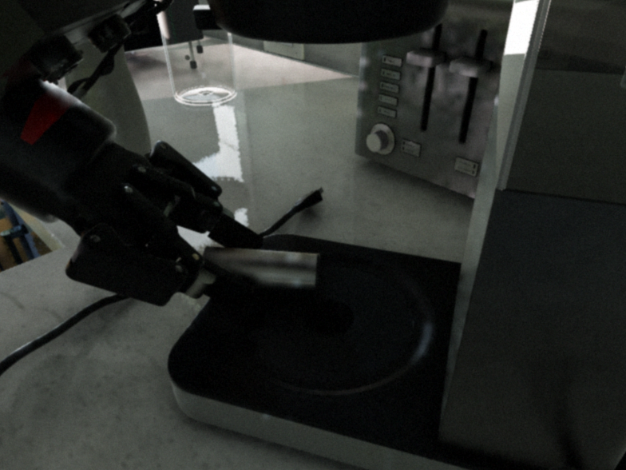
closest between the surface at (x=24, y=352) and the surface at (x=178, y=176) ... The surface at (x=24, y=352)
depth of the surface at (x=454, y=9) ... 45.1cm
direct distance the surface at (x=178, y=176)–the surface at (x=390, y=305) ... 19.0cm
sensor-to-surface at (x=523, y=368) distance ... 19.6cm
